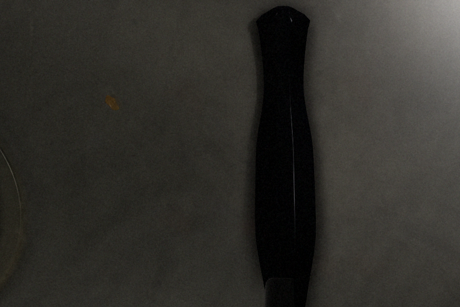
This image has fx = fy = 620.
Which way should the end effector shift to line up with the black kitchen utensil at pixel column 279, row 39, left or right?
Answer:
Left.
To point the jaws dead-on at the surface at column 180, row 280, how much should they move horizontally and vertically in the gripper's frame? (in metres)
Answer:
0.077m to the left; 0.037m down.
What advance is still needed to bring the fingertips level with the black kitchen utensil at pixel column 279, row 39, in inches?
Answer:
~3.9in.
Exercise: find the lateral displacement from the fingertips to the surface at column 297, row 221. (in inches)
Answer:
0.9in to the left.
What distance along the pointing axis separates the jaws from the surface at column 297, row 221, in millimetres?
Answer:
~96mm.
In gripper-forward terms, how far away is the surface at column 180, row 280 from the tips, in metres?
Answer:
~0.112m.
